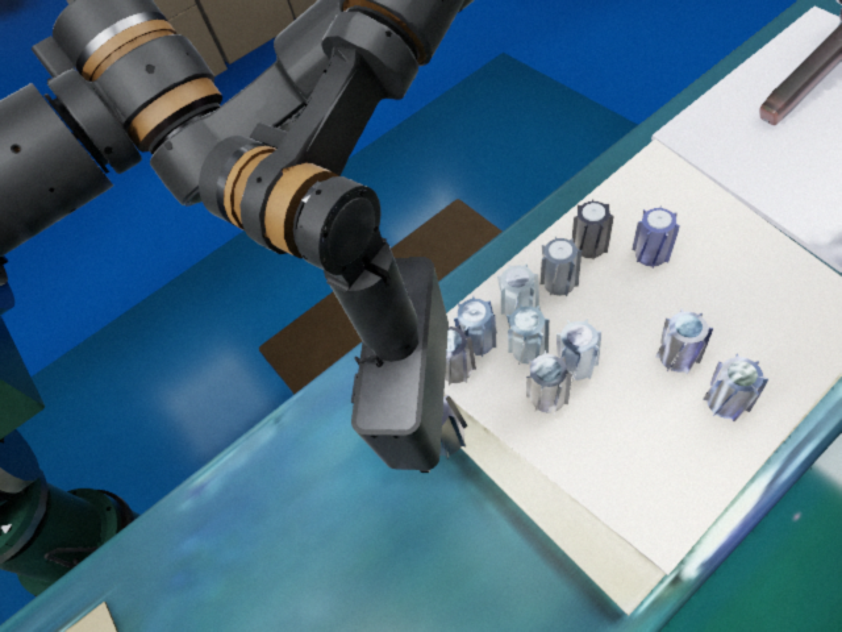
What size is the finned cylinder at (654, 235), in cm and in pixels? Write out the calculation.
Physical size: about 7.8 cm
Edge pixels: (645, 265), (664, 208)
Size in pixels = sqrt((664 - 645)^2 + (265 - 208)^2) = 60 px
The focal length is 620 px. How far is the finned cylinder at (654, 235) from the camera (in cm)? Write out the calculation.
Distance = focal length * physical size / size in pixels = 620 * 7.8 / 60 = 80.6 cm
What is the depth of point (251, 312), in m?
1.841
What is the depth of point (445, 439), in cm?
57.8
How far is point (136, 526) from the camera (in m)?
0.734
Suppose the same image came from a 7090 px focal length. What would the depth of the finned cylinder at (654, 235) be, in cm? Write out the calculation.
Distance = focal length * physical size / size in pixels = 7090 * 7.8 / 60 = 921.7 cm
